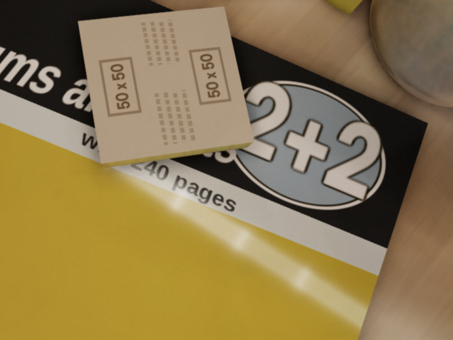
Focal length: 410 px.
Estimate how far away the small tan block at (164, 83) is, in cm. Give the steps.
Actual size ≈ 5.0 cm
Endpoints: (89, 94), (238, 73)
Size in the image = √((238 − 89)² + (94 − 73)²) = 150 px
Depth = focal length × actual size / size in the image = 410 × 5.0 / 150 = 13.7 cm
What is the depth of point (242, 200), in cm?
14.8
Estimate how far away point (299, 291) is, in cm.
14.7
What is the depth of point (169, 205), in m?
0.145
